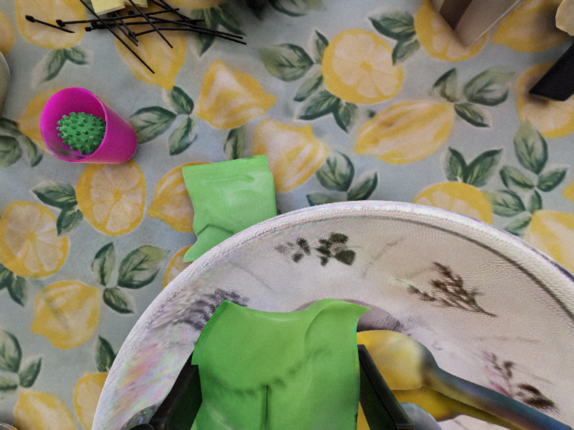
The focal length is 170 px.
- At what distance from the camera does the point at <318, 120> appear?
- 16.3 cm
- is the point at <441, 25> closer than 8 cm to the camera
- No
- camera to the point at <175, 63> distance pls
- 16.7 cm
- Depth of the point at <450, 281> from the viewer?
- 12.7 cm
